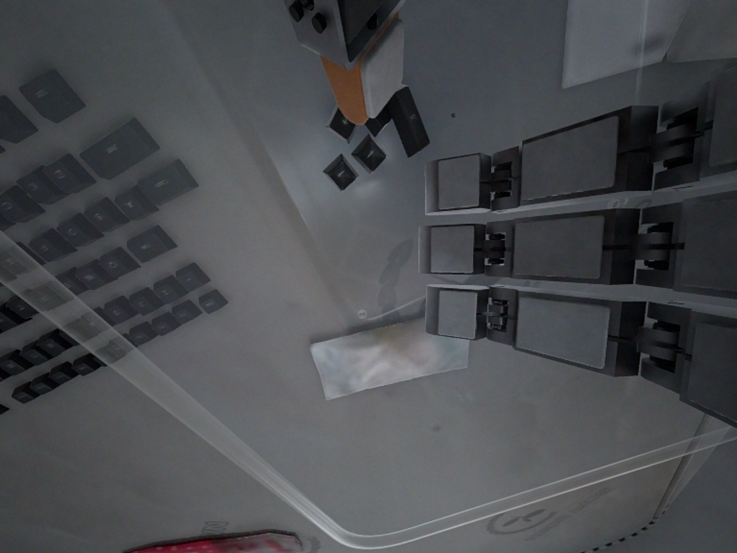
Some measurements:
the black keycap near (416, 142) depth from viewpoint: 145 millimetres
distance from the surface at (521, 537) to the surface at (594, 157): 816 millimetres
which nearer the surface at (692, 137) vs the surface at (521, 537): the surface at (692, 137)
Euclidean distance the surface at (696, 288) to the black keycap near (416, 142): 131 millimetres
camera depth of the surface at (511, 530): 521 millimetres
